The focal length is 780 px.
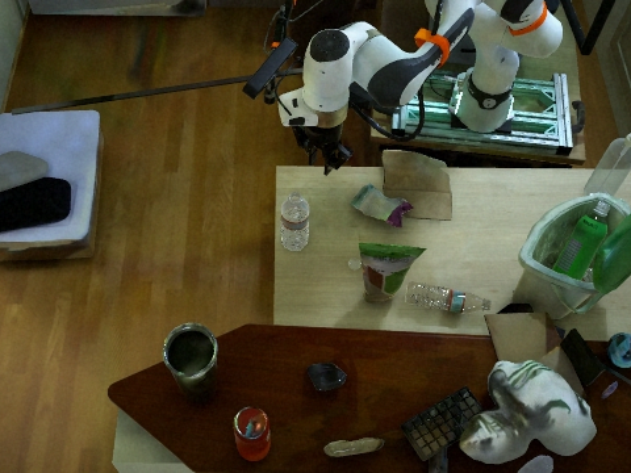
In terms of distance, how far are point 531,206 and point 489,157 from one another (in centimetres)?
32.5

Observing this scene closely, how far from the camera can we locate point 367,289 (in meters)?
1.747

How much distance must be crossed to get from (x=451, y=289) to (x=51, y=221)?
5.145ft

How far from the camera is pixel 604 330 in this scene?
178.5cm

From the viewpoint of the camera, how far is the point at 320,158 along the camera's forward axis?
311.9 centimetres

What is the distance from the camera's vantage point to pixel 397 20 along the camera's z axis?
2.454 m

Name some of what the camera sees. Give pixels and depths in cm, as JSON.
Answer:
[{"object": "white towel", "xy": [512, 388], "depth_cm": 146.6}, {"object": "clear pump bottle", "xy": [622, 162], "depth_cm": 181.0}, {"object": "green bottle", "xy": [576, 260], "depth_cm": 172.4}, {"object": "brown paper bag", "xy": [402, 179], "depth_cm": 197.6}]

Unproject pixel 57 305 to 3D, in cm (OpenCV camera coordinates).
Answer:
(-91.8, 24.5, 273.9)

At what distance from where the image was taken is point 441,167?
2.012m

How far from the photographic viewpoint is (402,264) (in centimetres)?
169.1

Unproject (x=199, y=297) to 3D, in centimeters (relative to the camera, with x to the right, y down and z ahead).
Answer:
(-41.8, 22.0, 277.7)

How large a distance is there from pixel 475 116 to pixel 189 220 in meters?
1.250

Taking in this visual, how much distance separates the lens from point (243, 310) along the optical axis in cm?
275.7

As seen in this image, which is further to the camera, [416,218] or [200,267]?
[200,267]

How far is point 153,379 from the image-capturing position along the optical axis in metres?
1.536

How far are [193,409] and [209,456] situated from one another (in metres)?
0.099

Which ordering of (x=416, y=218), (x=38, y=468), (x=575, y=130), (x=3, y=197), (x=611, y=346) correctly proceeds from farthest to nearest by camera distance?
(x=3, y=197) → (x=38, y=468) → (x=575, y=130) → (x=416, y=218) → (x=611, y=346)

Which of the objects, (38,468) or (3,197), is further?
(3,197)
